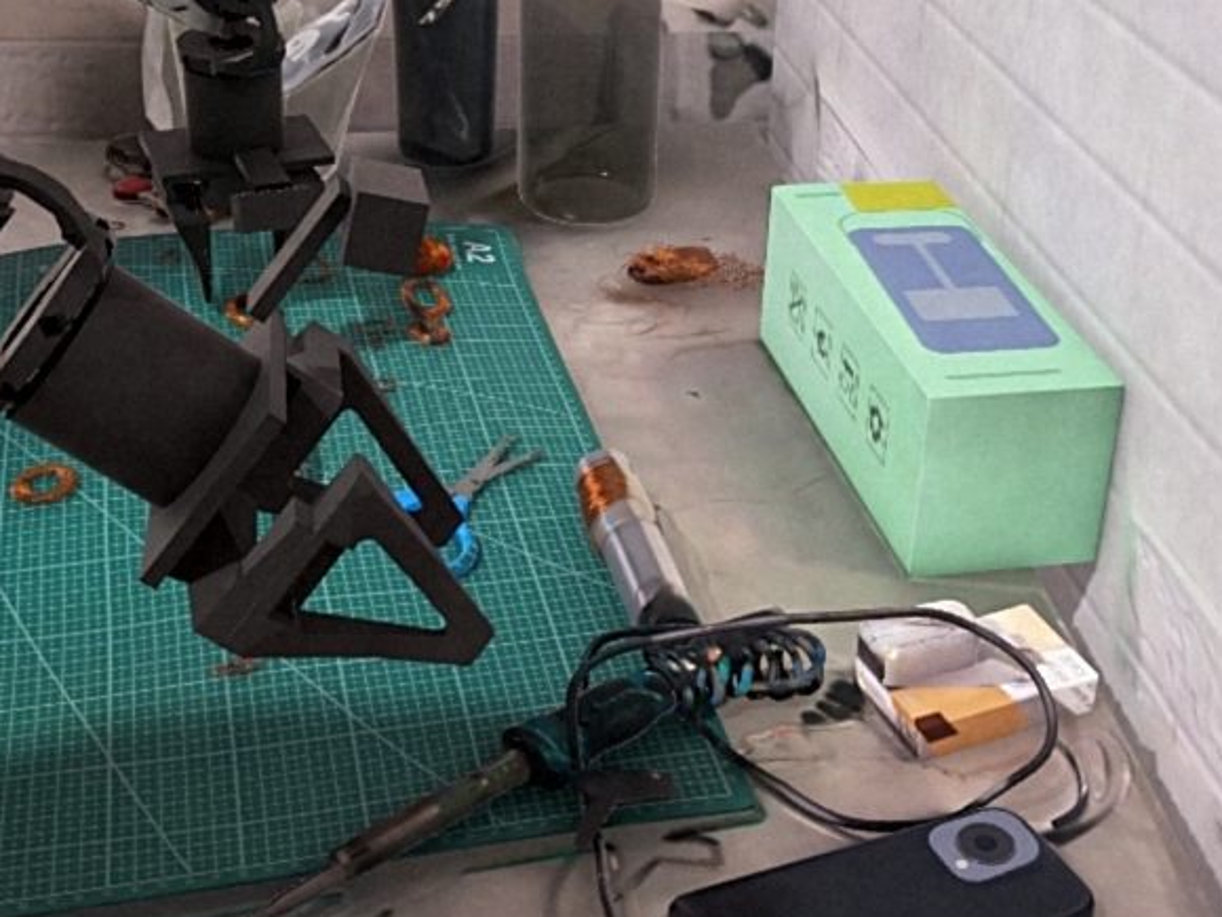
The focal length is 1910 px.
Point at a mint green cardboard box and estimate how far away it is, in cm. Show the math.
Location: (913, 319)
Edge pixels: (822, 442), (1046, 302)
Size in pixels = √((1046 - 822)² + (442 - 302)²) = 264 px
True size ≈ 15.7 cm
Depth = focal length × true size / size in pixels = 1910 × 15.7 / 264 = 113.6 cm
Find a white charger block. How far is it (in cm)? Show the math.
Location: (921, 644)
Edge pixels: (858, 651), (977, 651)
Size in pixels = 977 - 858 = 119 px
True size ≈ 5.6 cm
Depth = focal length × true size / size in pixels = 1910 × 5.6 / 119 = 89.9 cm
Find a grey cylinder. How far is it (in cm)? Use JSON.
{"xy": [597, 479], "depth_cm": 100.1}
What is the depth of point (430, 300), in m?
1.240
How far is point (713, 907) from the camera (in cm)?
76.2
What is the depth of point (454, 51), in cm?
141.6
